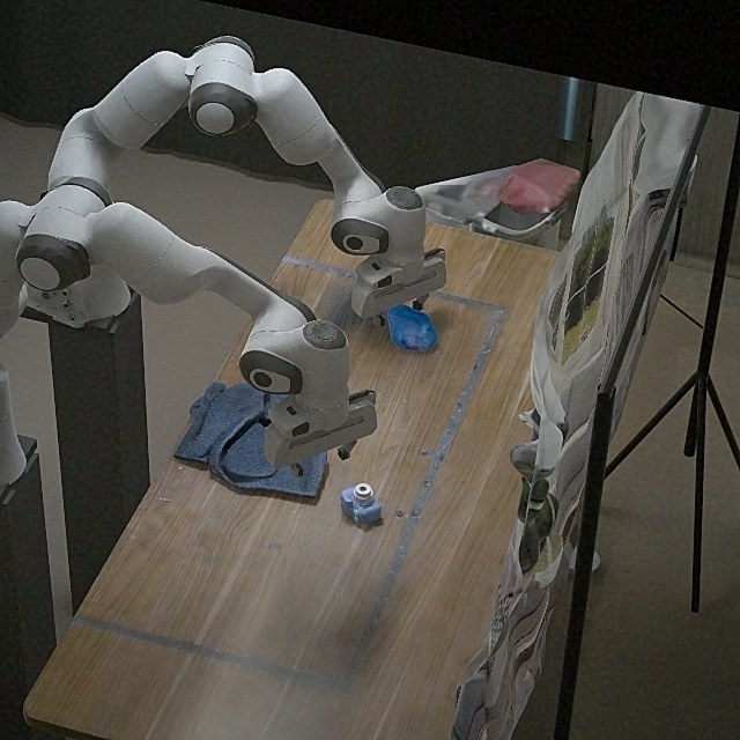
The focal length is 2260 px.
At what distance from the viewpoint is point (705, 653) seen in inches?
195.75

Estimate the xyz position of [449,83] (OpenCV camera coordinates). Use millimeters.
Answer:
(204, -737, 5819)

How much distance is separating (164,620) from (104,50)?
2.62 m

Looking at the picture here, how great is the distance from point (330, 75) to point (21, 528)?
2.15m

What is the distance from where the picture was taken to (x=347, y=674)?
3759 mm

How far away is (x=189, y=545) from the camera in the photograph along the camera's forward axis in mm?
3973

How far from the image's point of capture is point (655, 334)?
578.3 centimetres

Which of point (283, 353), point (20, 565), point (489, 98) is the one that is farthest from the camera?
point (489, 98)

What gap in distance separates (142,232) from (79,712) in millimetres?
791

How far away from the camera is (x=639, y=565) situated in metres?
5.17

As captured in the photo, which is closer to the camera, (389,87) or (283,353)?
(283,353)

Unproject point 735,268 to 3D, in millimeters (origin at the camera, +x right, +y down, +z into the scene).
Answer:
(962, -266, 5942)

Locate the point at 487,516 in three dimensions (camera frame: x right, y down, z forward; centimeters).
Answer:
(21.0, 26.2, 404.8)

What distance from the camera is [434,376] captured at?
4327 mm

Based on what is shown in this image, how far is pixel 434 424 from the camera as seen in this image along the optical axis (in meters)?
4.22

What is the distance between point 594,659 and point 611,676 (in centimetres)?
5.8

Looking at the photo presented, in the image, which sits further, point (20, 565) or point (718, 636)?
point (718, 636)

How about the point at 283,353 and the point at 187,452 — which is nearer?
the point at 283,353

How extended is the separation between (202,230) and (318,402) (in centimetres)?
243.2

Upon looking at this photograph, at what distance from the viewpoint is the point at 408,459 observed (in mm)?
4152

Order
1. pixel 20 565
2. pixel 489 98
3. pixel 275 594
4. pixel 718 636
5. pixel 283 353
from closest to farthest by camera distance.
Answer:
pixel 283 353, pixel 275 594, pixel 20 565, pixel 718 636, pixel 489 98

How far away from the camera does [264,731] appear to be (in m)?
3.66

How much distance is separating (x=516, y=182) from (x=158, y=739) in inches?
90.34
